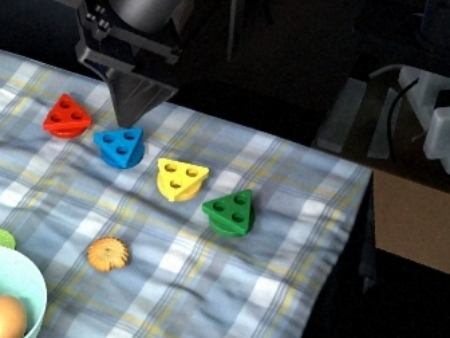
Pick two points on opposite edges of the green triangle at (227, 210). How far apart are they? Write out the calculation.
Physical size ≈ 4.6 cm
Edges: (202, 208), (250, 212)
Size in pixels = √((250 - 202)² + (212 - 208)²) = 48 px
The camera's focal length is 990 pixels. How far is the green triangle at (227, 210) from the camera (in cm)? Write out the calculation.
Distance = focal length · physical size / size in pixels = 990 · 4.6 / 48 = 94.9 cm
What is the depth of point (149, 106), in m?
0.908
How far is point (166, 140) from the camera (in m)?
1.035
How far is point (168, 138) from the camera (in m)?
1.036
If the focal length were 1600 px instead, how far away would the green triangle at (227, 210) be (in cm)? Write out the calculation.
Distance = focal length · physical size / size in pixels = 1600 · 4.6 / 48 = 153.3 cm
